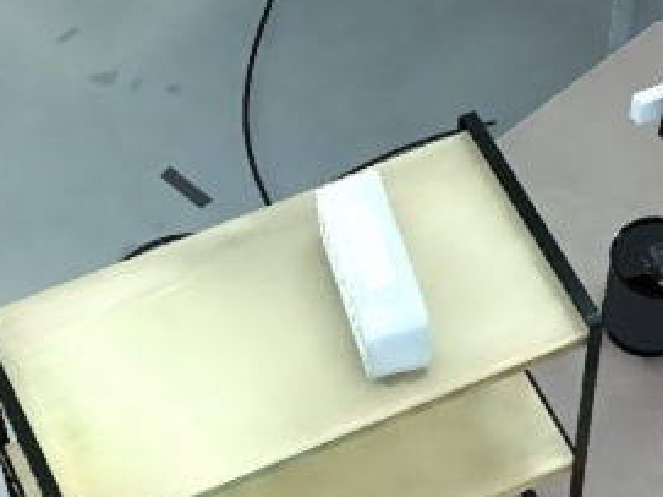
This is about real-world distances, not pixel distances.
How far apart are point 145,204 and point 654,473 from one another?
52.87 inches

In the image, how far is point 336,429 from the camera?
5.593 feet

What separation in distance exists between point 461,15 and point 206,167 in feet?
1.41

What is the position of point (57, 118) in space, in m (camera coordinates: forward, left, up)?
(3.371, 0.371, 0.176)

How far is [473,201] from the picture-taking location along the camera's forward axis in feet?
5.94

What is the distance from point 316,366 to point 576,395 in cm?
44.0

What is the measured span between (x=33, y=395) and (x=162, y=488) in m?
0.12

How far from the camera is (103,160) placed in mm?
3330

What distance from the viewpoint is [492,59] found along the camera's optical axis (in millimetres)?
3416

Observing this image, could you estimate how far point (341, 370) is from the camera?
173.1 centimetres

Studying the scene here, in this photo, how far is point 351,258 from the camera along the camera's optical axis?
67.01 inches

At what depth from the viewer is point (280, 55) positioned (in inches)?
134.93

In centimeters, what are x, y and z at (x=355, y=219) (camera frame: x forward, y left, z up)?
(171.7, -1.7, 2.0)

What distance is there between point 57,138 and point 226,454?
1708 mm

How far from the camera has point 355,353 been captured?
1.74 metres

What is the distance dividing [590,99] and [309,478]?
0.57 metres

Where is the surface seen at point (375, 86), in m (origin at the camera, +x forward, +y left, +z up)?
(3.393, -0.060, 0.219)

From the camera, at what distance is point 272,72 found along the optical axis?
134.27 inches
